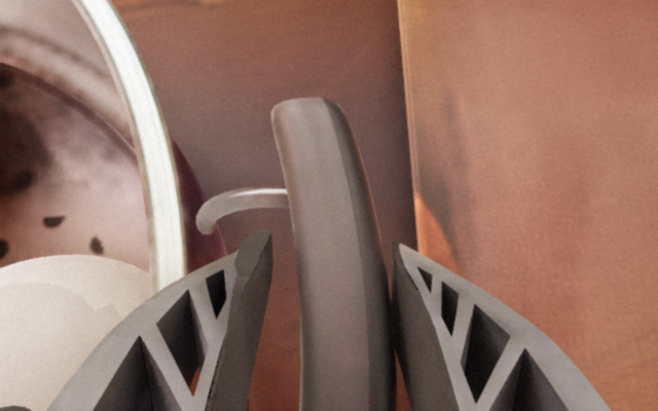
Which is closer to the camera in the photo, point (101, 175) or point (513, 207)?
point (513, 207)

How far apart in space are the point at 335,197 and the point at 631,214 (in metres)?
0.13

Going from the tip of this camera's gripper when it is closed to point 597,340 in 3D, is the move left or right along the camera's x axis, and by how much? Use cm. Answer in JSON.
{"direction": "right", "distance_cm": 7.8}

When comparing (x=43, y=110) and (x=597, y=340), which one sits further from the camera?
(x=43, y=110)

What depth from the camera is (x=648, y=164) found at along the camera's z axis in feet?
0.74

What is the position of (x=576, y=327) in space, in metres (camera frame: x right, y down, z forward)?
(0.073, 0.036, 0.208)

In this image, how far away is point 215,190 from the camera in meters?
0.27

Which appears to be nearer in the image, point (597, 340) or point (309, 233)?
point (309, 233)

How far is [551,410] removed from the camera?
96mm

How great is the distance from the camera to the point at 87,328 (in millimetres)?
190

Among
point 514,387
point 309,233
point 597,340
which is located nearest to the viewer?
point 514,387

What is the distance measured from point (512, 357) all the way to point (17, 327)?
5.58 inches

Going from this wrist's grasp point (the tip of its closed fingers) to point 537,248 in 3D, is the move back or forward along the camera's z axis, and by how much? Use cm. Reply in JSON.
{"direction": "forward", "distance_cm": 7.8}

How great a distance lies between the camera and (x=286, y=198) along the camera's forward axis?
5.64 inches

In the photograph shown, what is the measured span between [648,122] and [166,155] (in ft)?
0.53

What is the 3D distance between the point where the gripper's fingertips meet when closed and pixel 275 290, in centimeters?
11.3

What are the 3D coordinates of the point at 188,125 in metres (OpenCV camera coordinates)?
(-0.057, -0.032, 0.287)

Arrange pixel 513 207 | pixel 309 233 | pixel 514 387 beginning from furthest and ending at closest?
pixel 513 207
pixel 309 233
pixel 514 387

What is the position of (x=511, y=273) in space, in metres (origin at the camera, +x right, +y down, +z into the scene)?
(0.056, 0.021, 0.217)

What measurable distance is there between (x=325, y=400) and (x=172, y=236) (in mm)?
47

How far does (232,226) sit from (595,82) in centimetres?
13.8

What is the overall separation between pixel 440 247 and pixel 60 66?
159 mm

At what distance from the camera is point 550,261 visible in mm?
217

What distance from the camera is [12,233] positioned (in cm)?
25.0

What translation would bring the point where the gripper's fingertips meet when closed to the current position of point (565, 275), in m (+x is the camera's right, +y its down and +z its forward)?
(0.072, 0.005, 0.073)

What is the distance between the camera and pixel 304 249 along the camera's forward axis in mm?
131

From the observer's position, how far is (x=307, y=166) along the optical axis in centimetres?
13.7
